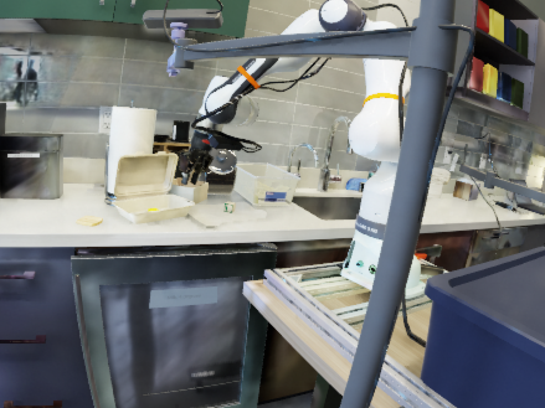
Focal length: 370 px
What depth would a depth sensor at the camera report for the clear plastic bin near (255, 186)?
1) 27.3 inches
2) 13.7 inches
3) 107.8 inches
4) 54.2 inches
4)
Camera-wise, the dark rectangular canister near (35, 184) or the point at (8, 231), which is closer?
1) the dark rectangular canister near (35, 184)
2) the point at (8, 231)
2)
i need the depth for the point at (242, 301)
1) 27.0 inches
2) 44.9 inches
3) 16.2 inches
2)
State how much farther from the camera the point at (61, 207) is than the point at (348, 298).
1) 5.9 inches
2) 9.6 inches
2)
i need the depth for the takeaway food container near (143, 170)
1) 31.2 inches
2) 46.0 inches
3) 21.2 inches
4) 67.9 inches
2)
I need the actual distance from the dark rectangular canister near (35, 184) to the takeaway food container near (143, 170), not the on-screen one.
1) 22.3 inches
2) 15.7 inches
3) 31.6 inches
2)
